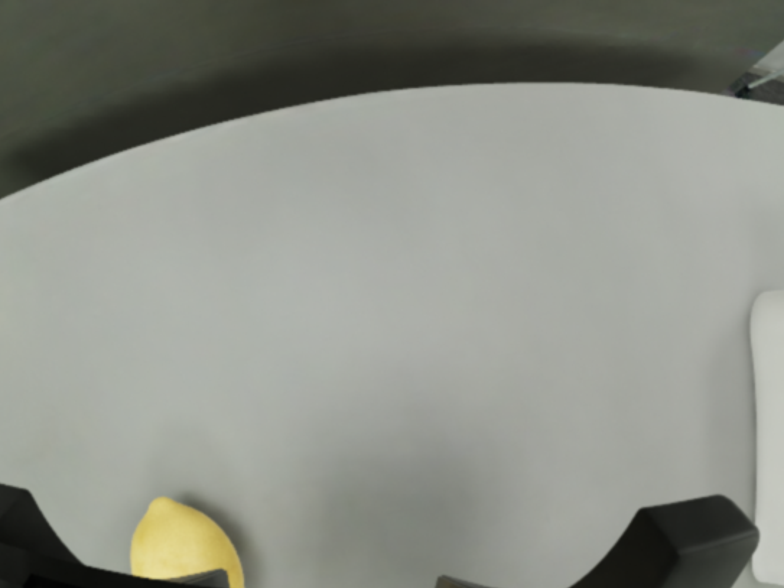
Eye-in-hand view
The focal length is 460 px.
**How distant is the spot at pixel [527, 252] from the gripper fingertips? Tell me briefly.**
The spot at pixel [527, 252] lies roughly 23.8cm from the fingertips.

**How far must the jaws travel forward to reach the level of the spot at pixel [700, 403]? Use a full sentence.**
Counting only the direction the gripper points, the spot at pixel [700, 403] is ahead of the jaw tips by 13.8cm.

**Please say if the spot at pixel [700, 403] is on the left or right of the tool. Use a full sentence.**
To center on the spot at pixel [700, 403], the arm must translate right.

